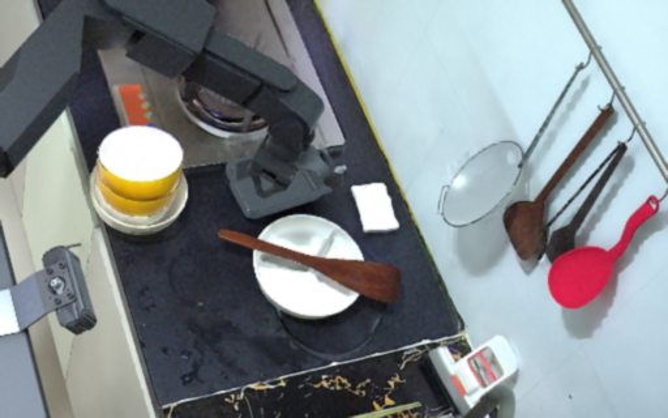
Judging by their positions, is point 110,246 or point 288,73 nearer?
point 288,73

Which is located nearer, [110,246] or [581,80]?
[581,80]

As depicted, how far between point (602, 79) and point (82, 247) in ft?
3.239

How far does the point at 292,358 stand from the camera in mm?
1776

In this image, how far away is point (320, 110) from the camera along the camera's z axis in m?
1.605

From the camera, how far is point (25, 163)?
239.1 centimetres

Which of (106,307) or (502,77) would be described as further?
(106,307)

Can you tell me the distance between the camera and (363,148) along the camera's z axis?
2053 mm

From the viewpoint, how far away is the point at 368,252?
1929mm

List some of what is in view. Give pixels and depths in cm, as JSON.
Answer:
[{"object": "yellow bowl", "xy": [129, 173], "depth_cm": 178.0}, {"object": "red ladle", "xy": [589, 274], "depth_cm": 150.2}, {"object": "skimmer", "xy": [471, 197], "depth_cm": 172.2}, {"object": "hanging wooden turner", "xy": [527, 216], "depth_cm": 163.0}, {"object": "brown wooden spatula", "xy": [375, 278], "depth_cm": 184.5}, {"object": "hanging grey turner", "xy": [559, 247], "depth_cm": 155.4}]

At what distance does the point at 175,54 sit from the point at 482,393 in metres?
0.742

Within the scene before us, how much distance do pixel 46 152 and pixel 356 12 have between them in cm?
66.5

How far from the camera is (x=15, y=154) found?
132.9 cm

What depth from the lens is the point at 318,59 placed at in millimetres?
2142

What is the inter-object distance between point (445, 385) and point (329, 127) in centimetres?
54.0

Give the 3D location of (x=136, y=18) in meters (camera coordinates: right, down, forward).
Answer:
(-0.260, -0.250, 1.438)

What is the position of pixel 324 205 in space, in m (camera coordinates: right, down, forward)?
(-0.018, -0.006, 1.957)

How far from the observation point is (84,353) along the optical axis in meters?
2.121
